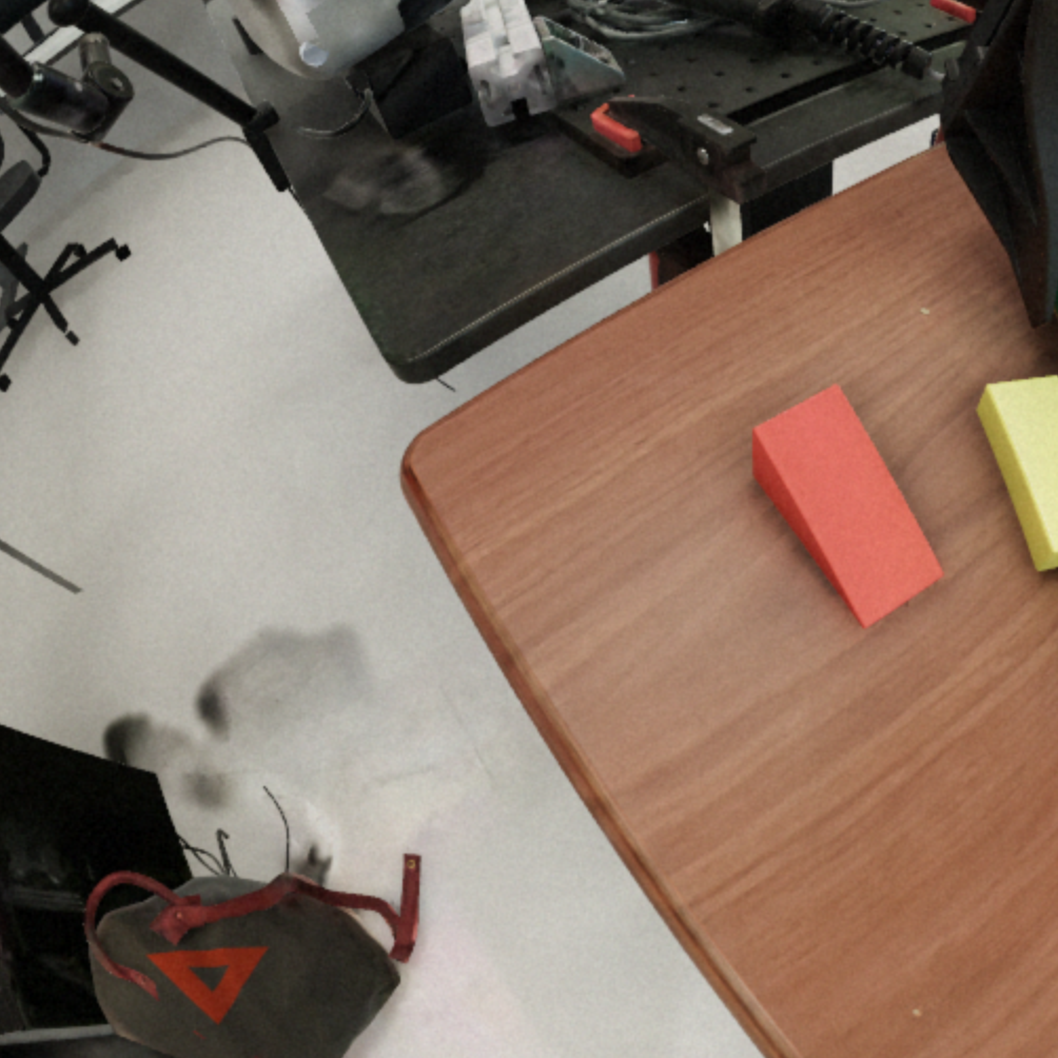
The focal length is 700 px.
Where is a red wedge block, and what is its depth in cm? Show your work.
Location: (886, 557)
Opposite edges: (784, 411), (900, 604)
Size in the image = √((900 - 784)² + (604 - 411)²) = 225 px
Real size ≈ 6.5 cm
Distance = focal length × real size / size in the image = 700 × 6.5 / 225 = 20.2 cm
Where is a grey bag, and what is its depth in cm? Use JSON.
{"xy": [308, 955], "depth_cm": 66.3}
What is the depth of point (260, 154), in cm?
43.6
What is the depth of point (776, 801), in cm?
17.1
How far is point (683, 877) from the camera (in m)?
0.166
